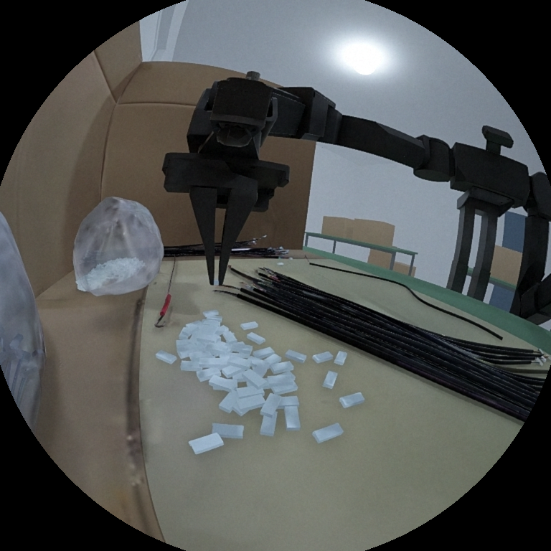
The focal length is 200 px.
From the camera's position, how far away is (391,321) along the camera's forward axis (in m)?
0.177

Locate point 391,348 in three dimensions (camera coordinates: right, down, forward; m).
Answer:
(0.095, 0.060, 0.137)

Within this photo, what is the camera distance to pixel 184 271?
311mm

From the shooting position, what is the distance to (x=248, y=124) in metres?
0.071

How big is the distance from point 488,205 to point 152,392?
2.733 ft

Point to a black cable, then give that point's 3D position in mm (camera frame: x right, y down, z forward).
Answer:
[454, 314], at (272, 59, 212)

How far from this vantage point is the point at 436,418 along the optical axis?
68mm

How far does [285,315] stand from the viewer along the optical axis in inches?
7.43

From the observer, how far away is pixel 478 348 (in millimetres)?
120

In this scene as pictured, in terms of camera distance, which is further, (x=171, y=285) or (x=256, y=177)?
(x=171, y=285)

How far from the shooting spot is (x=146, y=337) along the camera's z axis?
0.416ft

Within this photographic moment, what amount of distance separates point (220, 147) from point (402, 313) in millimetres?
273

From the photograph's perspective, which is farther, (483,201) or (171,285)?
(483,201)

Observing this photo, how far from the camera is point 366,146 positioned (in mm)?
371

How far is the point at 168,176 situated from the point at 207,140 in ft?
0.126

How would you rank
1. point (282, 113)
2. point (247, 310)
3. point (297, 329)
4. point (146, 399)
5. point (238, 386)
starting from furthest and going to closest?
point (282, 113), point (247, 310), point (297, 329), point (238, 386), point (146, 399)

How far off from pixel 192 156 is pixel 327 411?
0.186 metres

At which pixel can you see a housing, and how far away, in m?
[204, 440], 0.060 m

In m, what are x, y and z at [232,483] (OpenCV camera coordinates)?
(-0.016, 0.079, 0.044)
